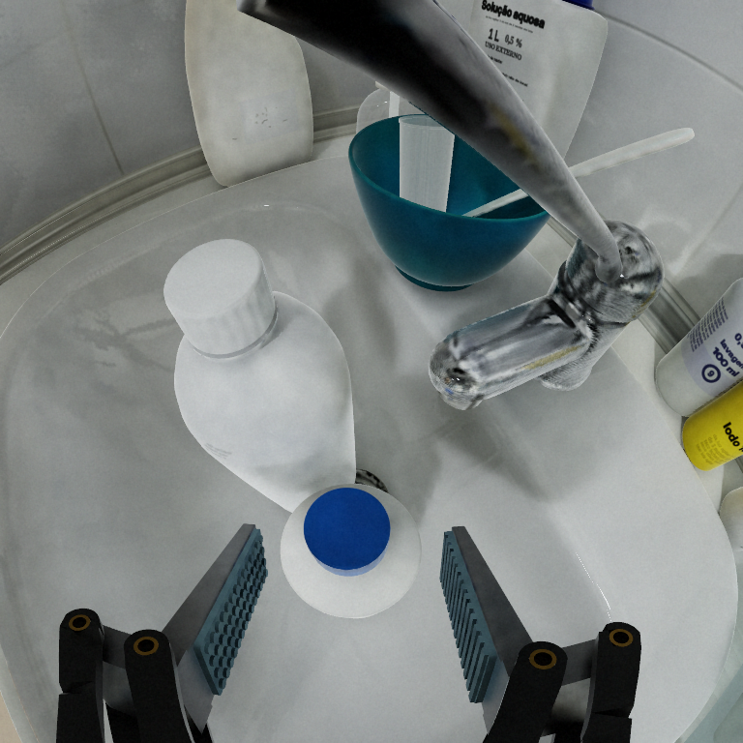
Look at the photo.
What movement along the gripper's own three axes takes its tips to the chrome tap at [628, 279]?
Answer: right: 0.114 metres, up: 0.104 metres and forward: 0.015 metres
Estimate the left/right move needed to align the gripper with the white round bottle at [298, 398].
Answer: left: 0.019 metres
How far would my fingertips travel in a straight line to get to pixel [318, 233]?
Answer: 0.256 metres
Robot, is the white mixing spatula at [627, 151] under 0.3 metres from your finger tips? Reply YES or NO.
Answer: YES
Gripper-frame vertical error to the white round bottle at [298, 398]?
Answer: up: 0.056 metres
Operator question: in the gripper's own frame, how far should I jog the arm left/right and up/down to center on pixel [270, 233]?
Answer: left: 0.083 metres and up: 0.161 metres
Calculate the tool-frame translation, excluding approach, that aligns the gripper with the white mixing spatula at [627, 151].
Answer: right: 0.115 metres and up: 0.160 metres
